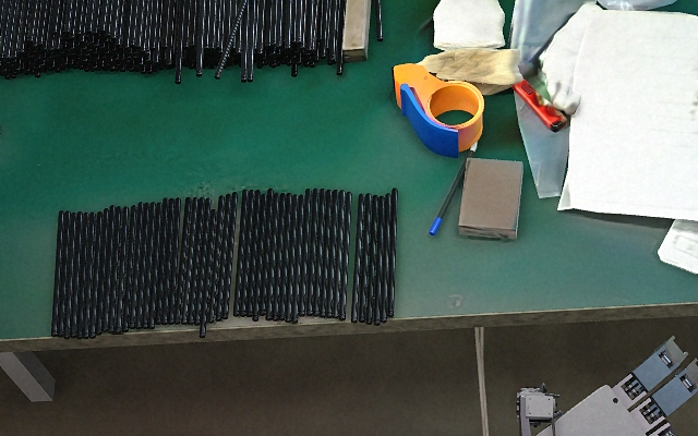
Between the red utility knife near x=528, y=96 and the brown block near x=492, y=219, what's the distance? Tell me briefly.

About 0.19 m.

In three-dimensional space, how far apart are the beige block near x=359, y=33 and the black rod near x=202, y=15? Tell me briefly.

Best guess: 0.21 m.

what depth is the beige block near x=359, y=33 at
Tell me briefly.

Roughly 1.82 m from the viewpoint.

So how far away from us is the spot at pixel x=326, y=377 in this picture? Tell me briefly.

I'd say 2.39 m.

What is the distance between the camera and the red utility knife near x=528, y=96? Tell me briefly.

1.76 m, roughly.

